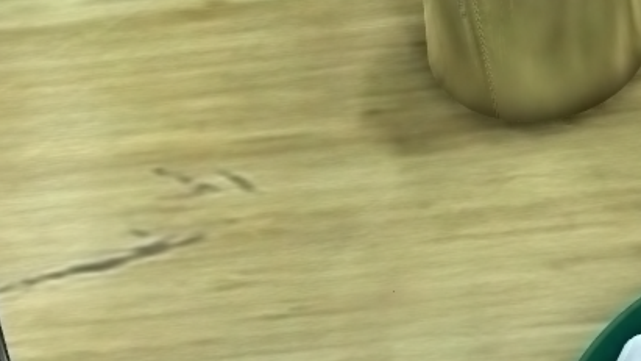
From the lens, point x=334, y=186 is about 1.89 m away.
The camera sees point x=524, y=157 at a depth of 1.89 m.
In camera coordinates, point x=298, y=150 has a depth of 1.90 m.
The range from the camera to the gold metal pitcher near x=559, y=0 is 1.86 m.
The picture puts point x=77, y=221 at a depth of 1.89 m.
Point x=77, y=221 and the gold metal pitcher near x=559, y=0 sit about 0.18 m from each other.
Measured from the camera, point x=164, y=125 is 1.92 m away.
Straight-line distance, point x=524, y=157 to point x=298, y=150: 0.08 m.
